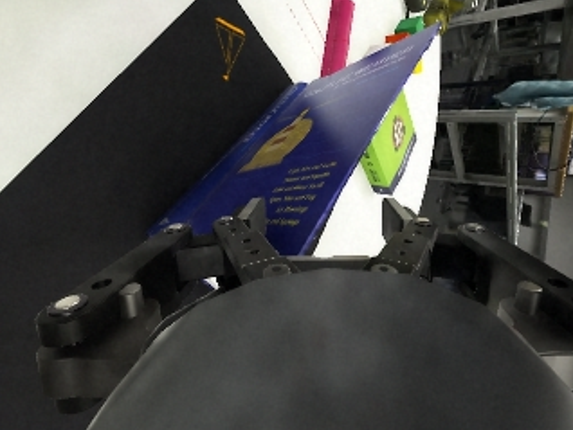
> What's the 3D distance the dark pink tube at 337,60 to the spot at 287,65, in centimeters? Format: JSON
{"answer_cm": 9.8}
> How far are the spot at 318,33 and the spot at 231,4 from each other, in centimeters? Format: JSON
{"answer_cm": 16.5}
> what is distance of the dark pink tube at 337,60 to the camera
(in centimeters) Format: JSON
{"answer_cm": 44.1}
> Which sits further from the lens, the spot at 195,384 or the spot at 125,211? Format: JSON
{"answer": "spot at 125,211"}
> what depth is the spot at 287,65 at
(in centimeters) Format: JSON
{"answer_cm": 39.8}
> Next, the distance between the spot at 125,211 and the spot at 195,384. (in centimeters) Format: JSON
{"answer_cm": 29.4}
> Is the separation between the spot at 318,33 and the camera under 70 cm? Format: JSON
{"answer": true}
